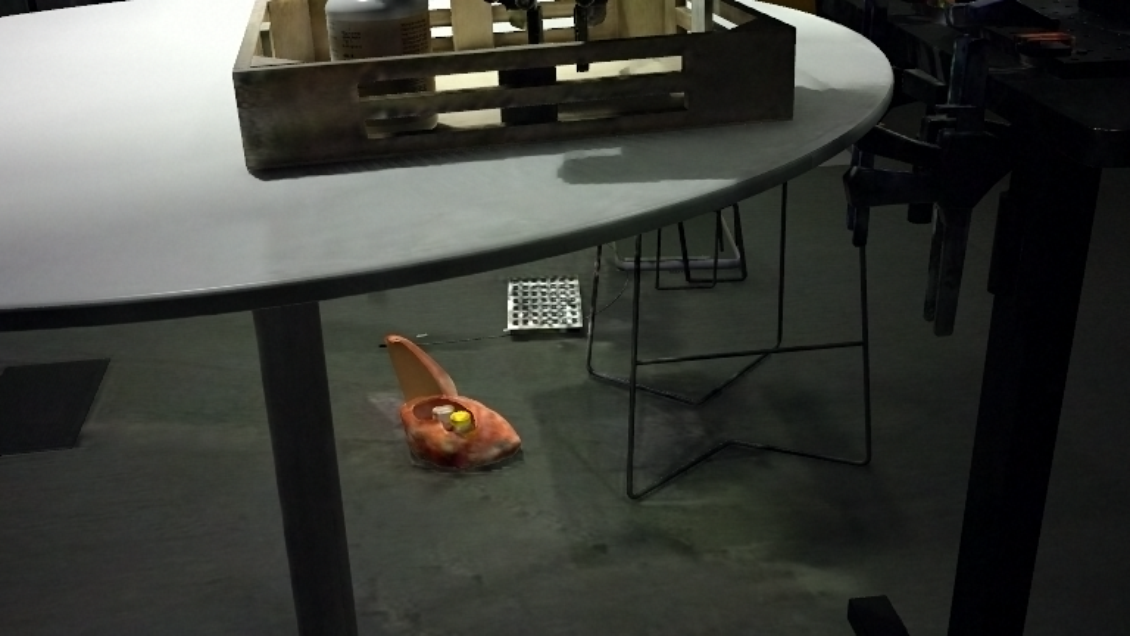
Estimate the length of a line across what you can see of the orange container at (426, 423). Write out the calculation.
True size ≈ 15.1 cm
Opposite edges: (409, 445), (455, 389)
Size in pixels = √((455 - 409)² + (445 - 389)²) = 72 px
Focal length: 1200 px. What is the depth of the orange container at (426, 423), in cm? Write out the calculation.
Distance = focal length × true size / size in pixels = 1200 × 15.1 / 72 = 251.7 cm
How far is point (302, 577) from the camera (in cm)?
101.8
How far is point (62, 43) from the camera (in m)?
1.014
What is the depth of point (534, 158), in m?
0.621
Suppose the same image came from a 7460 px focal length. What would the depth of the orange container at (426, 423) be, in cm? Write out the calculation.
Distance = focal length × true size / size in pixels = 7460 × 15.1 / 72 = 1564.5 cm
